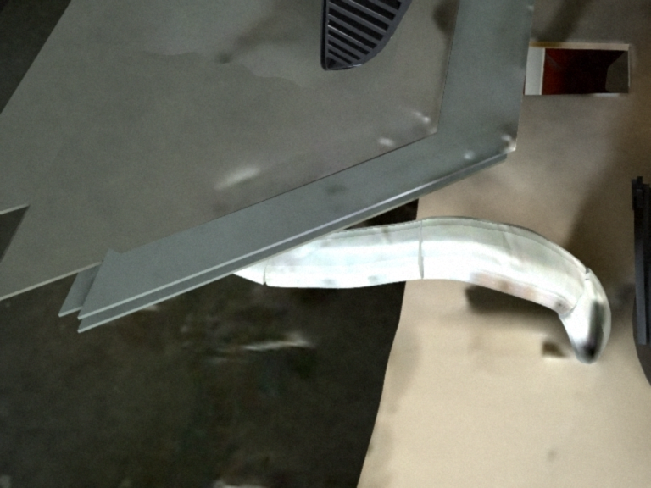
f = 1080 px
1. What's the distance from my viewpoint to the grey metal strip at (212, 158)?
(A) 6.0 centimetres (B) 12.2 centimetres (C) 50.6 centimetres (D) 24.9 centimetres
(D)
2. What depth does the camera see point (600, 366) at?
(A) 15.6 centimetres (B) 25.4 centimetres (C) 9.6 centimetres
(B)
3. What depth does the camera see point (501, 368) at?
(A) 25.6 centimetres (B) 12.9 centimetres (C) 36.1 centimetres (D) 18.2 centimetres
(A)
